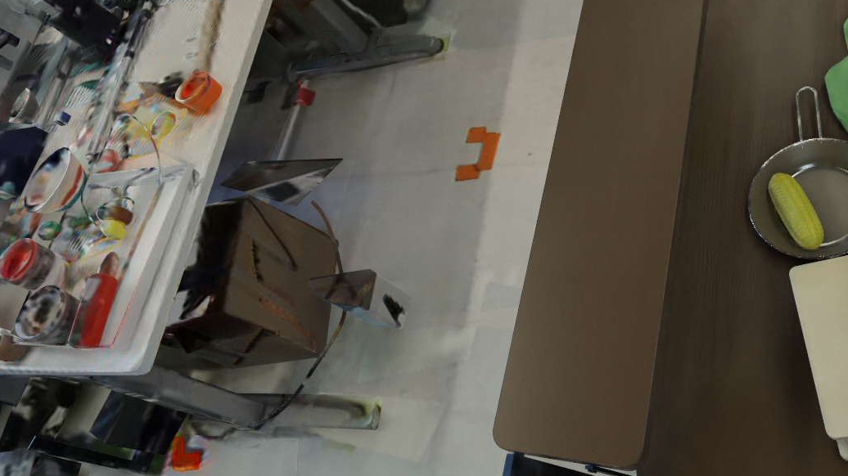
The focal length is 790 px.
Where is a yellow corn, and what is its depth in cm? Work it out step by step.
Location: (813, 234)
Endpoints: (775, 174), (816, 248)
Apparent span = √((816 − 775)² + (248 − 174)²) = 85 px
Real span ≈ 9.1 cm
Distance = focal length × real span ÷ apparent span = 790 × 9.1 ÷ 85 = 84.6 cm
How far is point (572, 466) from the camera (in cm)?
154.9
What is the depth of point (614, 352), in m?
0.720
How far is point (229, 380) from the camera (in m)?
2.077
